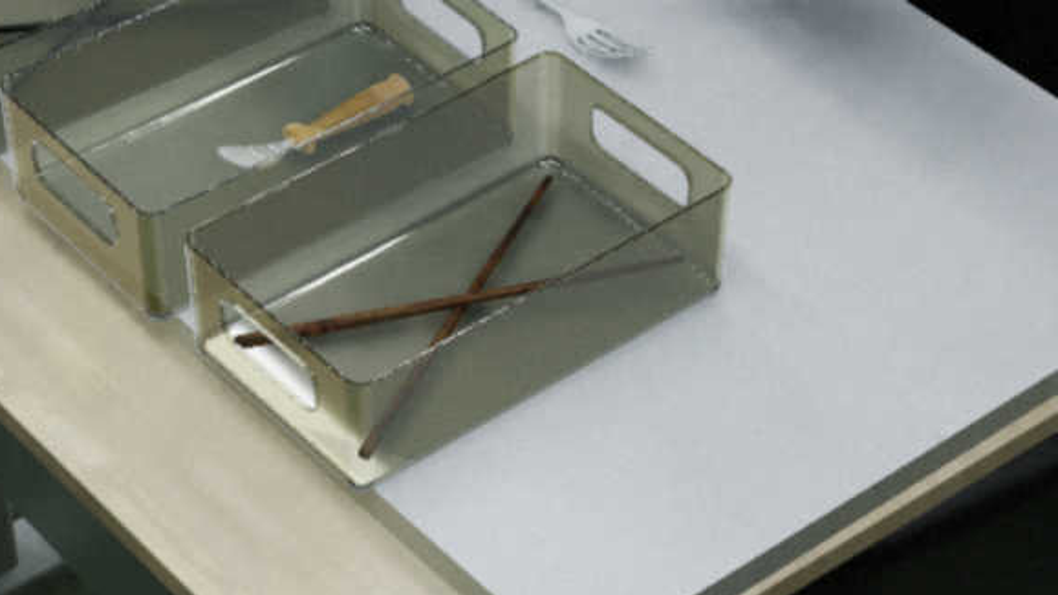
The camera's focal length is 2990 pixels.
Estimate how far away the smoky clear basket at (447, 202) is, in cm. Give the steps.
Real size ~ 27.8 cm
Edges: (238, 384), (677, 135)
Size in the image = sqrt((677 - 238)**2 + (384 - 135)**2) = 505 px
Depth = focal length * real size / size in the image = 2990 * 27.8 / 505 = 164.6 cm
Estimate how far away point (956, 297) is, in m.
1.63
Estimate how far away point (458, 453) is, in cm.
155.6
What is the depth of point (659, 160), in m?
1.72
